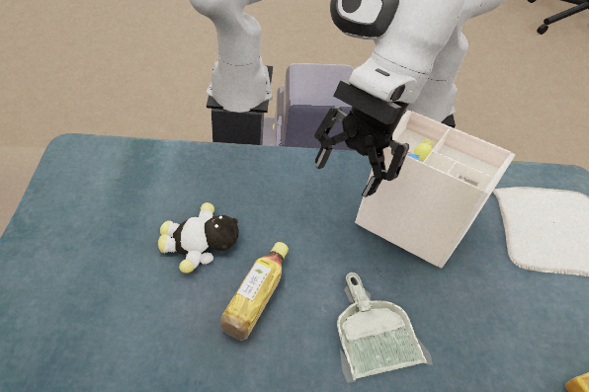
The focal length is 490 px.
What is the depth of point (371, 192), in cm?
78.3
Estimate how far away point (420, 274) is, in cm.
102.4
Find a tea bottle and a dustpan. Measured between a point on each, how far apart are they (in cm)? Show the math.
Tea bottle: pixel (250, 296), depth: about 92.8 cm
Dustpan: pixel (381, 328), depth: about 92.9 cm
Difference across the image: about 25.6 cm
Depth difference = 92.9 - 92.8 = 0.1 cm
Straight-line distance = sqrt(difference across the image^2 + depth difference^2) = sqrt(25.6^2 + 0.1^2) = 25.6 cm
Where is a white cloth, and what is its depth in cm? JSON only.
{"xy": [525, 205], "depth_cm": 113.1}
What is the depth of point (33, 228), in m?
1.10
